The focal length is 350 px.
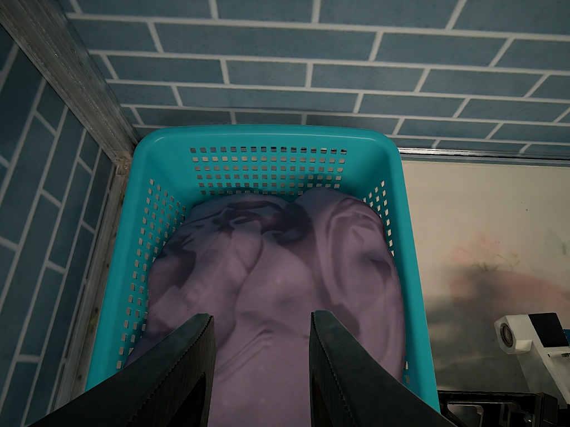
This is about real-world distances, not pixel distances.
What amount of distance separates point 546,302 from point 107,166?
22.41 inches

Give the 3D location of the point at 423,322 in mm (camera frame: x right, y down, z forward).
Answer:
(110, 87, 282)

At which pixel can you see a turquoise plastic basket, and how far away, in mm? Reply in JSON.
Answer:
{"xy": [375, 167], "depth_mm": 370}

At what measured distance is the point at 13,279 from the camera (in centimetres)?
31.9

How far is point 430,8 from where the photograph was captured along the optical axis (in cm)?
30.9

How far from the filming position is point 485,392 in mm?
281

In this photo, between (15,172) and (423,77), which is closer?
(15,172)

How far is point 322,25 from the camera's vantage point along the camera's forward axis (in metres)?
0.329

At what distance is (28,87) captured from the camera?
332 mm

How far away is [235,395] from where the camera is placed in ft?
0.847

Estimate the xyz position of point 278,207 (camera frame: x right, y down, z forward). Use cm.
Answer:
(-0.7, -0.6, 38.5)

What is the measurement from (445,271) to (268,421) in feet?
0.866

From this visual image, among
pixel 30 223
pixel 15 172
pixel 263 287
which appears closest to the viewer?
pixel 263 287

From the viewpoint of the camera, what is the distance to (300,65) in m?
0.373

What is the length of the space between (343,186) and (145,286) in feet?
0.777

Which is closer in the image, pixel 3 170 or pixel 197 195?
pixel 3 170

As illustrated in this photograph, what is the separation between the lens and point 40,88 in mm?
349

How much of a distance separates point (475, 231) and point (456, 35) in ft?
0.736
